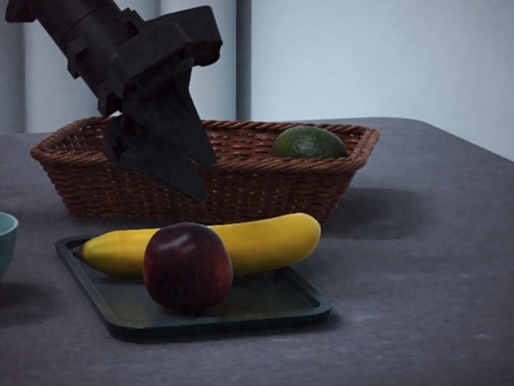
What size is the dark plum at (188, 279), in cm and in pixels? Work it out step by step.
Actual size ≈ 6.3 cm
Opposite edges: (182, 222), (192, 311)
Apparent size = √((192 − 182)² + (311 − 222)²) = 90 px
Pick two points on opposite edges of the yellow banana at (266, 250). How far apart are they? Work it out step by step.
Actual size ≈ 3.8 cm
Opposite edges: (262, 220), (270, 270)
Apparent size = √((270 − 262)² + (270 − 220)²) = 51 px
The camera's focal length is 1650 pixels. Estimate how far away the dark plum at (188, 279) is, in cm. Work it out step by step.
Distance from the camera = focal length × actual size ÷ apparent size = 1650 × 6.3 ÷ 90 = 115.5 cm
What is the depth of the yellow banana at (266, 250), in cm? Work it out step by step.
Distance from the camera = focal length × actual size ÷ apparent size = 1650 × 3.8 ÷ 51 = 122.9 cm
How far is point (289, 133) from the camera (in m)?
1.531
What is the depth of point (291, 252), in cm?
126.6
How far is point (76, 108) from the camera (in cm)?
266.3
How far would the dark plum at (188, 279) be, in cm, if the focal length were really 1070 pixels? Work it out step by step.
Distance from the camera = focal length × actual size ÷ apparent size = 1070 × 6.3 ÷ 90 = 74.9 cm
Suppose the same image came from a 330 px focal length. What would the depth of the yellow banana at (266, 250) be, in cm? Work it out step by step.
Distance from the camera = focal length × actual size ÷ apparent size = 330 × 3.8 ÷ 51 = 24.6 cm
